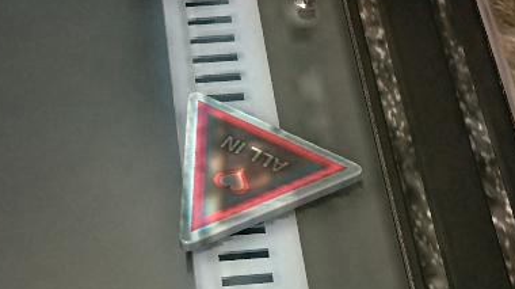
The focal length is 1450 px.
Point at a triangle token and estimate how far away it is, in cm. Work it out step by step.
Pixel: (218, 185)
Opposite edges: (183, 171), (356, 182)
Size in the image = sqrt((356 - 183)**2 + (182 - 171)**2) = 173 px
Actual size ~ 6.3 cm
Distance = focal length * actual size / size in the image = 1450 * 6.3 / 173 = 52.8 cm
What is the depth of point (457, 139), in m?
0.553
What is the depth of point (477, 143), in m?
0.556
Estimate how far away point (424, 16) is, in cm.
59.7
